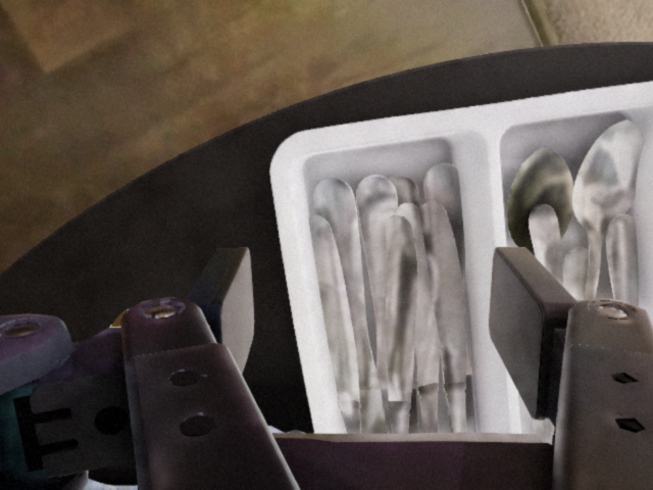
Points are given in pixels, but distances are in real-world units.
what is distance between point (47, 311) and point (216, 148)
126 mm
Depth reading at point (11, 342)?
81 mm
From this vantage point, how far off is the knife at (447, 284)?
312 mm
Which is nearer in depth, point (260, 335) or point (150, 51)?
point (260, 335)
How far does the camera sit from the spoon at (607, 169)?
307 mm
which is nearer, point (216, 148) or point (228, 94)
point (216, 148)
